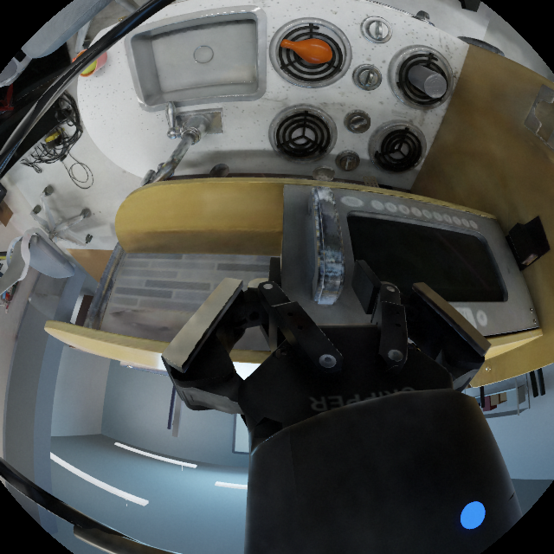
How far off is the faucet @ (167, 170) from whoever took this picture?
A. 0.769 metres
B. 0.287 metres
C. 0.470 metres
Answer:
B.
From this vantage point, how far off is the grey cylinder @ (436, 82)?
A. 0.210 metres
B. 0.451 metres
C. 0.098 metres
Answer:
A.
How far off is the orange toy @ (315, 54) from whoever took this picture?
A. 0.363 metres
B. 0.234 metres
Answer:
B.
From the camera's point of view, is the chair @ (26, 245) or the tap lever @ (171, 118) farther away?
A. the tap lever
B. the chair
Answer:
B.
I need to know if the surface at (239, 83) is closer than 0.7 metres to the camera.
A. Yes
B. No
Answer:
A.
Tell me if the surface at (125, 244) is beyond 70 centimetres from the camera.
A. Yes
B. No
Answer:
B.
